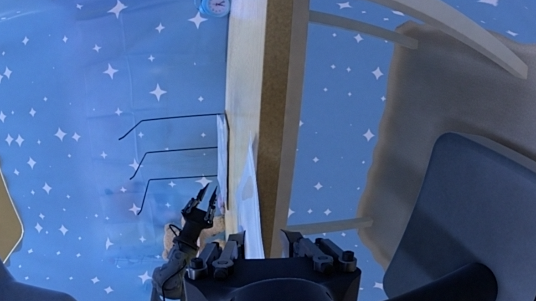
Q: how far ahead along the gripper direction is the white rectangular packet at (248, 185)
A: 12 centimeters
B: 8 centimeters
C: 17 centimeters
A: B
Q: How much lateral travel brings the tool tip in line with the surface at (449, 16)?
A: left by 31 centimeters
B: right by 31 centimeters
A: B
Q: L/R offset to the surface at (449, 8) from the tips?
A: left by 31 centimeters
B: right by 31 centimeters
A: B
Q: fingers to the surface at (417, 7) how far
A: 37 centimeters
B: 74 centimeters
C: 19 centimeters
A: A
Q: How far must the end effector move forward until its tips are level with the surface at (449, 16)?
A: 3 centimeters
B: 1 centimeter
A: A
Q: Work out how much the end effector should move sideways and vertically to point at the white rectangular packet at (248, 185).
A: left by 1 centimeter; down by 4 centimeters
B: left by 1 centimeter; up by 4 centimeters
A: B
